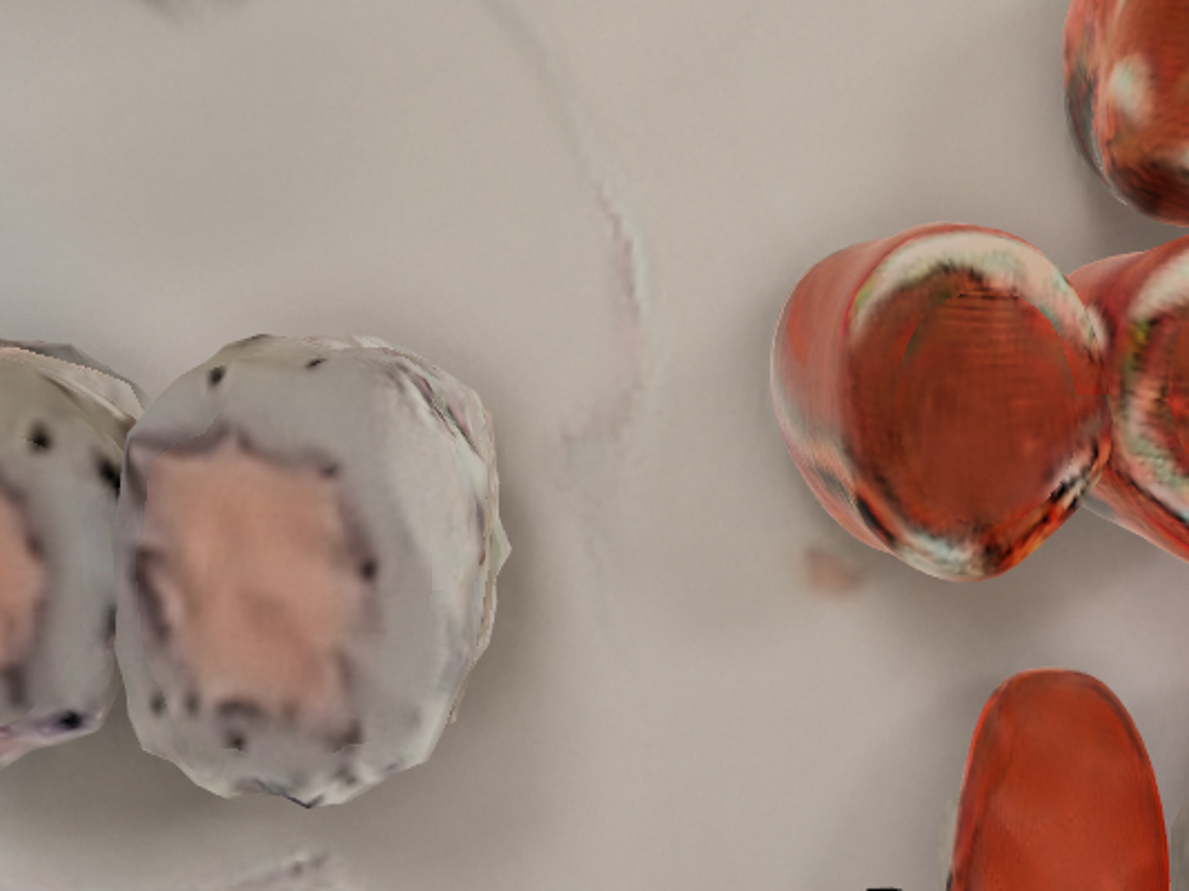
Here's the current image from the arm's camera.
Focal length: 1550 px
Tell me how wide the sushi roll near (x=335, y=517) is. [centimetres] Number only. Answer: 4
Looking at this photo, what's the depth of the sushi roll near (x=335, y=517)? [centimetres] Number only. Answer: 14
